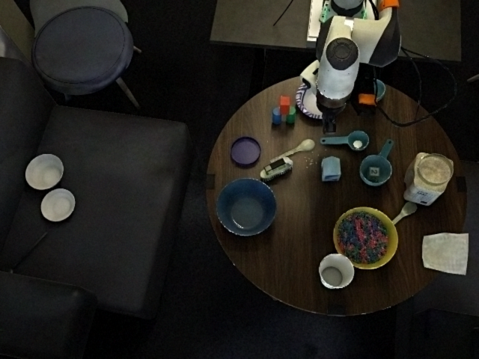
Could a parallel gripper set to 0.2 m close around the gravel?
A) Yes
B) No
-> A
Could a parallel gripper set to 0.2 m close around the purple lid?
A) No
B) Yes
-> B
Could a parallel gripper set to 0.3 m close around the white paper at pixel 453,250?
A) Yes
B) No
-> A
Could a parallel gripper set to 0.39 m close around the dark blue bowl at pixel 246,209?
A) Yes
B) No
-> A
How far into the scene is the yellow bowl at pixel 388,224, counting from the camera?
A) 2.98 m
B) 0.63 m
C) 0.29 m
D) 1.37 m
-> D
In three-dimensional space, how far apart are the gravel at pixel 372,240 and the clear container at pixel 430,173?
A) 0.24 m
B) 0.38 m
-> A
